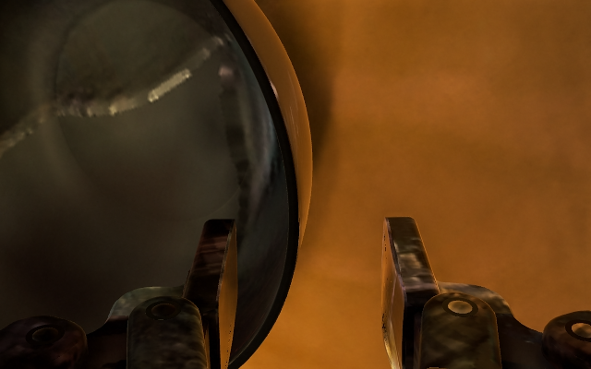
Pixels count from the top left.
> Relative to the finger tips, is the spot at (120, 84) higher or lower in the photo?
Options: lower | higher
higher
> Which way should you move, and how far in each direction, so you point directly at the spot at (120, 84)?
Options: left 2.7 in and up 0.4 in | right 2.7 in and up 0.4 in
left 2.7 in and up 0.4 in
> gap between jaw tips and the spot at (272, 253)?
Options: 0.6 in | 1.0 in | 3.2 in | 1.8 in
3.2 in
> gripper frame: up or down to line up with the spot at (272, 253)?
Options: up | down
down
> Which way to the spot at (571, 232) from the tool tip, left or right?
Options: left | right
right
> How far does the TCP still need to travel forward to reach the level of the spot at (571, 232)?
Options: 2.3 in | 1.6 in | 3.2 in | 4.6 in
2.3 in
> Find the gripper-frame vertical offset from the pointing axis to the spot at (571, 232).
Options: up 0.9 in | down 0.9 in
down 0.9 in
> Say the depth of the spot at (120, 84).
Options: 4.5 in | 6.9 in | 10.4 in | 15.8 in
10.4 in
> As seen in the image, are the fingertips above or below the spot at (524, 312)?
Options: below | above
above
